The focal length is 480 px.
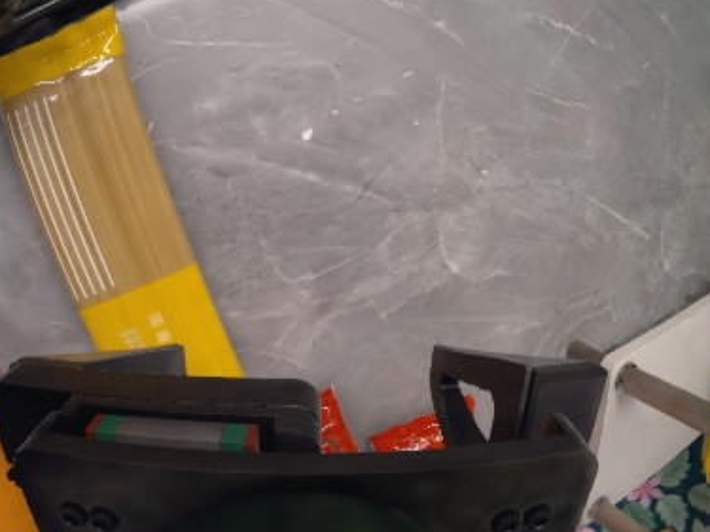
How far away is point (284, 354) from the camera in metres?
0.31

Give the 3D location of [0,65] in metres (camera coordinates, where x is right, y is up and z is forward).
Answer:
(-0.189, 0.108, 0.194)

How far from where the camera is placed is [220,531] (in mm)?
60

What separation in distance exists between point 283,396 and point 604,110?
0.41m

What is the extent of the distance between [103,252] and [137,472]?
0.670 feet

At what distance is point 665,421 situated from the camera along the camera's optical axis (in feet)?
1.40

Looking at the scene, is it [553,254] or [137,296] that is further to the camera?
[553,254]

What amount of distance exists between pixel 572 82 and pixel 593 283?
183 millimetres

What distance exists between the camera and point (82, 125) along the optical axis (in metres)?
0.22

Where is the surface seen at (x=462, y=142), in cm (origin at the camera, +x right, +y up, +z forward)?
(7.7, 8.6, 32.8)

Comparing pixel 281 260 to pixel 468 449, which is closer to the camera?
pixel 468 449

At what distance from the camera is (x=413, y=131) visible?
1.023 feet

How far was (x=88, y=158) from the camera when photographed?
0.730 feet

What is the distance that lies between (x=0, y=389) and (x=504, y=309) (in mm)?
357

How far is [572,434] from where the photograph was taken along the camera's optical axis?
7.6 centimetres

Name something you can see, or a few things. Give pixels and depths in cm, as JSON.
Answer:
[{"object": "yellow spaghetti bag", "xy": [48, 99], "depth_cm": 20.6}]

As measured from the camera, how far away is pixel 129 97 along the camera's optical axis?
0.23 meters

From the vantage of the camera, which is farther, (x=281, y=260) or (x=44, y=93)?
(x=281, y=260)
